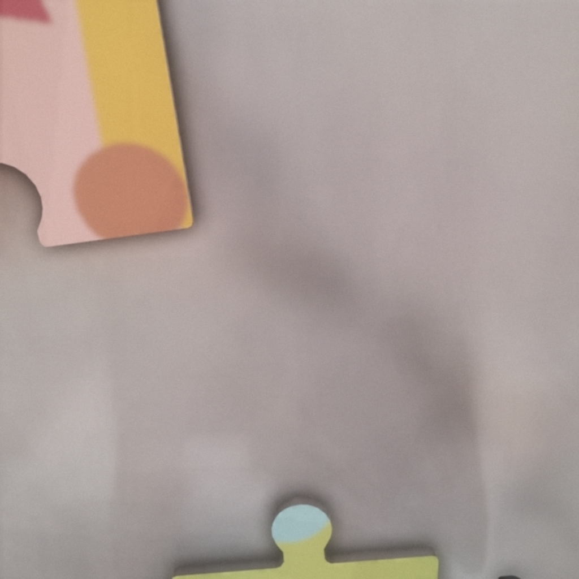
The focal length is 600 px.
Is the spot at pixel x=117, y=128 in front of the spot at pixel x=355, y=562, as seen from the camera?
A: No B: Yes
B
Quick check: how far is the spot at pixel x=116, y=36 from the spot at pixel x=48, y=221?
2.7 cm
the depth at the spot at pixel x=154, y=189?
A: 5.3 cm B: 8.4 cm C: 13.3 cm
B
